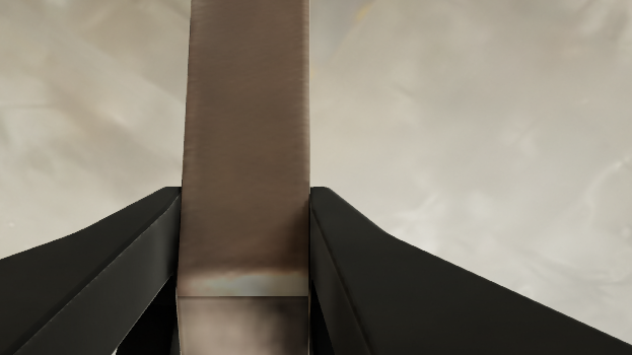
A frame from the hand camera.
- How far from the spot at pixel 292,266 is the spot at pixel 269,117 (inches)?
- The distance is about 1.4in.
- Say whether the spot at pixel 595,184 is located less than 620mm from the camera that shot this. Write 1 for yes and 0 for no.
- 1
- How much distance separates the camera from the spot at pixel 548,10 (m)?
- Its depth is about 0.307m.
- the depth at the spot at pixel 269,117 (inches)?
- Estimated at 5.5in.
